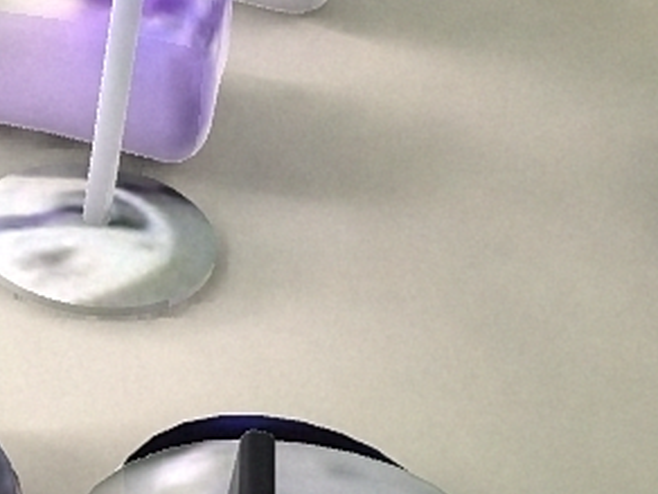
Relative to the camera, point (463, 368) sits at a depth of 534 mm.
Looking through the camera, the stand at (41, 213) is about 543 mm away.
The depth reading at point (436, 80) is 696 mm.
